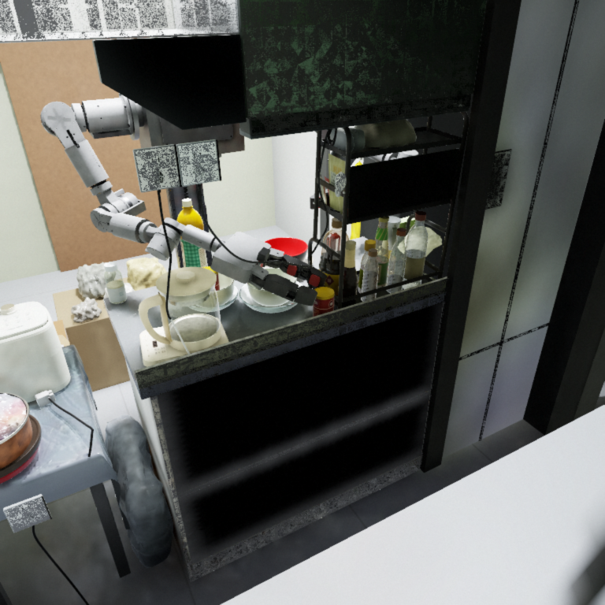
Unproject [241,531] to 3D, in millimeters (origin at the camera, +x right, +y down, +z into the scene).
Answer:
(-196, 736, 1618)

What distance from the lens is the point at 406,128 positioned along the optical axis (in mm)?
1304

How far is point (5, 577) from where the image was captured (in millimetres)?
1632

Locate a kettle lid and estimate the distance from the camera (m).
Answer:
[181, 286], 1.221 m

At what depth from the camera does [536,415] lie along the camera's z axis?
2.143 metres

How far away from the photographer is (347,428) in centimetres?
164.7

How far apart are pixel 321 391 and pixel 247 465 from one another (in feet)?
1.012

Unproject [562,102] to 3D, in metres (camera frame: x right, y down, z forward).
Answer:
(0.755, -0.579, 1.461)

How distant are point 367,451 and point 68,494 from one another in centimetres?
94.8

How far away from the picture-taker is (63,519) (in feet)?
5.953

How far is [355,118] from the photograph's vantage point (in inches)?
45.47

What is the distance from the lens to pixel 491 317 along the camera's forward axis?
5.775ft

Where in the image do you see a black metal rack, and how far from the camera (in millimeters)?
[365,201], 1300 millimeters

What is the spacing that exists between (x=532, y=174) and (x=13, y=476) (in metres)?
1.683

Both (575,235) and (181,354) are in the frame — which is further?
(575,235)

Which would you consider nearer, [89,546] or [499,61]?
[499,61]

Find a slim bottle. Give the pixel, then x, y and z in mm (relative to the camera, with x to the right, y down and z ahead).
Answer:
(399, 269), at (291, -100, 1505)

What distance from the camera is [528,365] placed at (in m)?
2.036

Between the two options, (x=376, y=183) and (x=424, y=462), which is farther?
(x=424, y=462)

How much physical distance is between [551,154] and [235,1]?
1073mm
